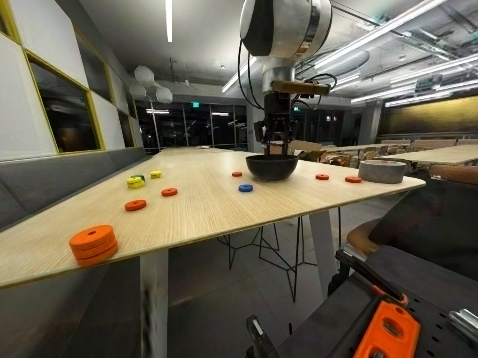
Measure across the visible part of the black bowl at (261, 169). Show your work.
Real span ≈ 14.4 cm
Opposite edges: (247, 167), (295, 167)
Span in the image = 295 - 247 = 48 px
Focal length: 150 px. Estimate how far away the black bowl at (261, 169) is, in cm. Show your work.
Depth = focal length × real span / span in the image = 150 × 14.4 / 48 = 45.0 cm
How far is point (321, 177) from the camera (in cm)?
44.8
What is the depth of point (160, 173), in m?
0.57
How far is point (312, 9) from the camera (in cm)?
26.9
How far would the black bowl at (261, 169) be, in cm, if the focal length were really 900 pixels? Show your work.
Depth = focal length × real span / span in the image = 900 × 14.4 / 48 = 270.0 cm
